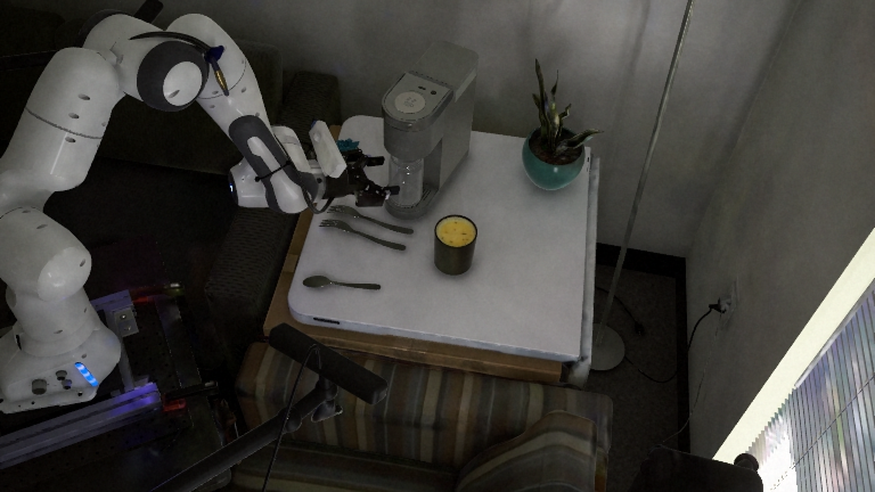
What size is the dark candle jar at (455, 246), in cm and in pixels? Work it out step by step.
Actual size ~ 12.6 cm
Endpoints: (455, 215), (455, 275)
Apparent size = 275 - 215 = 60 px
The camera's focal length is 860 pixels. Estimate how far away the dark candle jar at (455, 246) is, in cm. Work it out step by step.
Distance = focal length * actual size / apparent size = 860 * 12.6 / 60 = 180.6 cm
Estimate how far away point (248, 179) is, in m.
1.656
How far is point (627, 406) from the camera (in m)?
2.423
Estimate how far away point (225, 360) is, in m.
2.085
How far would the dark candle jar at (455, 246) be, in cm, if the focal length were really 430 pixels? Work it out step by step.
Distance = focal length * actual size / apparent size = 430 * 12.6 / 60 = 90.3 cm
